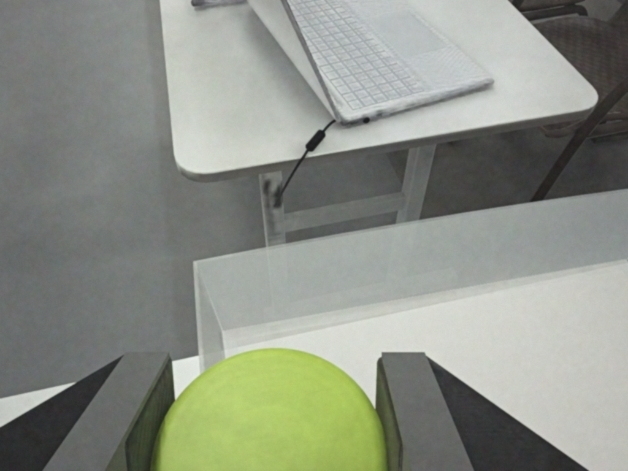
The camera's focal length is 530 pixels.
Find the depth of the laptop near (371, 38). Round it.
82cm.
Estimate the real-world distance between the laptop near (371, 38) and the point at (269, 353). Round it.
82cm.
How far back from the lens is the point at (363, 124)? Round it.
70cm.
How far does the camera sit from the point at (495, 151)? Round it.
170cm.
